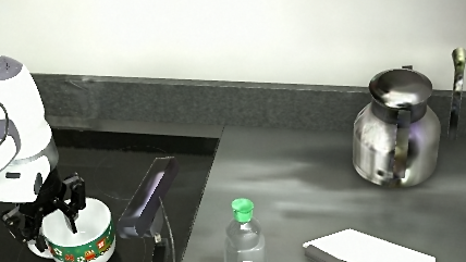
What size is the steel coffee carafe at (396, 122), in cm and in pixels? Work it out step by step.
True span ≈ 22.1 cm
Opposite edges: (396, 68), (396, 188)
Span in pixels = 188 − 68 = 120 px
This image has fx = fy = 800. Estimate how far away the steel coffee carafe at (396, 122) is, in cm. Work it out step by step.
Distance from the camera = focal length × true span / span in pixels = 800 × 22.1 / 120 = 147.3 cm
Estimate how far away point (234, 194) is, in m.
1.551
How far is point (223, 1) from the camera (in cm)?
151.4
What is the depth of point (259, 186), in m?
1.561
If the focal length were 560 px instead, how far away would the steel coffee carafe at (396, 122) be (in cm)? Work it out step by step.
Distance from the camera = focal length × true span / span in pixels = 560 × 22.1 / 120 = 103.1 cm
